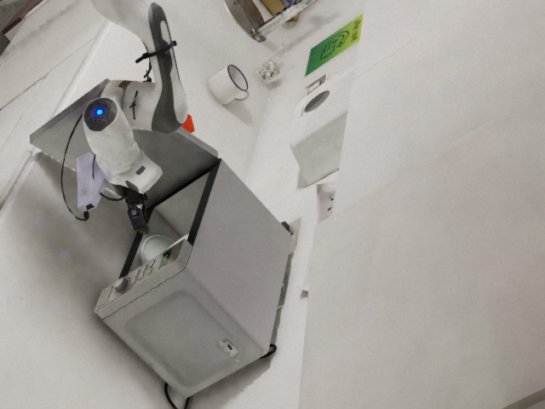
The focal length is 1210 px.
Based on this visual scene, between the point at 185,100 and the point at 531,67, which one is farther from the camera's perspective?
the point at 185,100

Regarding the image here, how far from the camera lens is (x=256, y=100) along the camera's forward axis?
373.2 cm

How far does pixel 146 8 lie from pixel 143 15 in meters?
0.017

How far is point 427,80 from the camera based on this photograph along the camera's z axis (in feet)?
7.481

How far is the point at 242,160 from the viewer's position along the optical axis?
3445 millimetres

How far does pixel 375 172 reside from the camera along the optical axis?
6.995ft

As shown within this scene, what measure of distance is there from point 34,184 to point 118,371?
0.440 m

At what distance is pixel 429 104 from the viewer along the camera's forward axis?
2194mm

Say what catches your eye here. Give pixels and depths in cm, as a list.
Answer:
- enamel mug (224, 88): 347.8 cm

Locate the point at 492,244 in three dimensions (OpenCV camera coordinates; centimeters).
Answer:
(30.2, 5.4, 166.0)

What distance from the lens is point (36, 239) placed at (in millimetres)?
2497

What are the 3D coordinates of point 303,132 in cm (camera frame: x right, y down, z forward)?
(7.7, -17.9, 301.5)

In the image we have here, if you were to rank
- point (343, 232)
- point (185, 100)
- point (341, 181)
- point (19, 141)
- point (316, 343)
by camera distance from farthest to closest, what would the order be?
point (19, 141) > point (185, 100) > point (341, 181) > point (343, 232) > point (316, 343)

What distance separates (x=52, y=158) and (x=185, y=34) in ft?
3.229

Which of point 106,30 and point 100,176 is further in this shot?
point 106,30

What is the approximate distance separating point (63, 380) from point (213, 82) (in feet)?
4.476

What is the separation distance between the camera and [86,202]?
242.6 cm

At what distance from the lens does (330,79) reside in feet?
10.342
